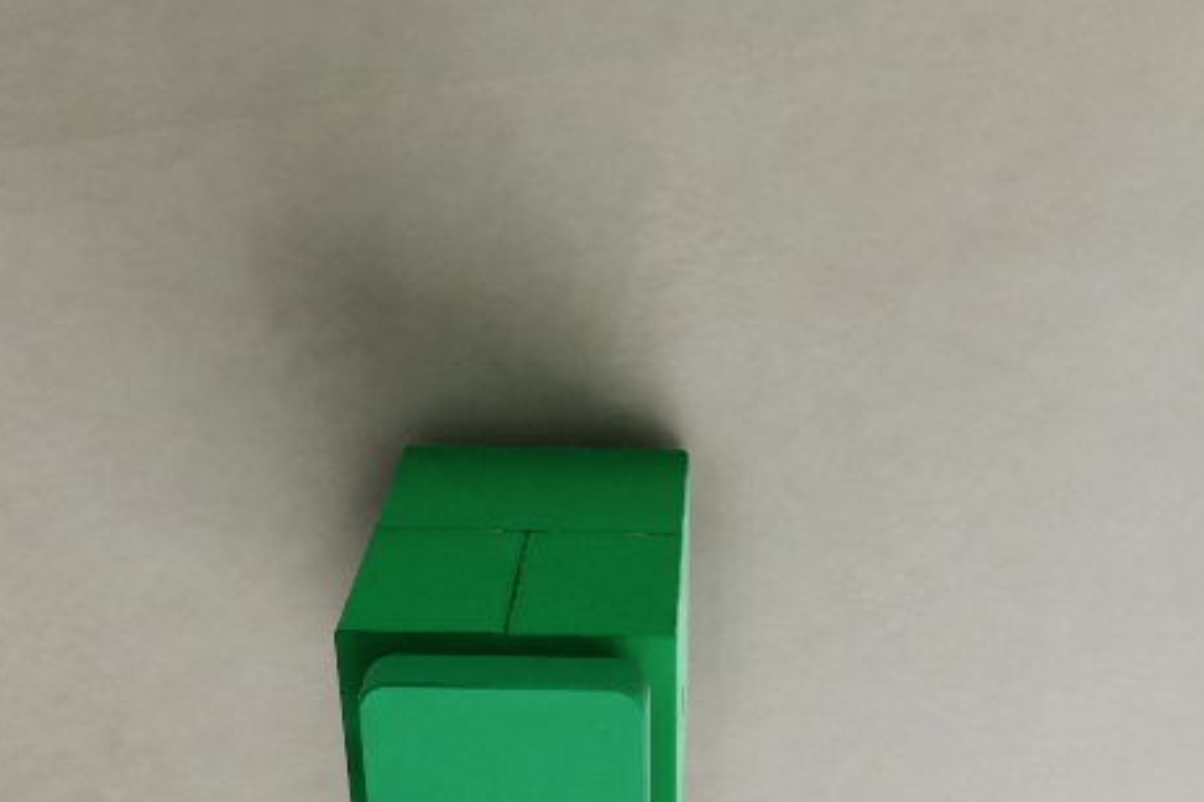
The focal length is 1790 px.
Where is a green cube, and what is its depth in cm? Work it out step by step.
Position in the image: (528, 740)
Edges: (337, 676), (686, 682)
Apparent size = √((686 - 337)² + (682 - 676)²) = 349 px
True size ≈ 3.3 cm
Distance from the camera = focal length · true size / apparent size = 1790 · 3.3 / 349 = 16.9 cm
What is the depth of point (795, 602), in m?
0.209
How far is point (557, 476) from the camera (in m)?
0.193
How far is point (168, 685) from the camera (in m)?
0.214
